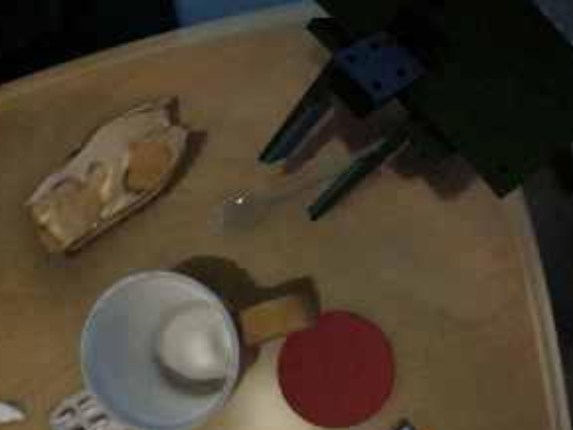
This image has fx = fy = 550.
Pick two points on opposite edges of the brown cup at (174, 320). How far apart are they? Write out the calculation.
True size ~ 8.3 cm
Edge pixels: (132, 275), (237, 388)
Size in the image = sqrt((237 - 132)**2 + (388 - 275)**2) = 154 px
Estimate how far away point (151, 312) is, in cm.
37.3
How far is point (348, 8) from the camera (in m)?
0.229
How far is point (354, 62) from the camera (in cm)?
21.0
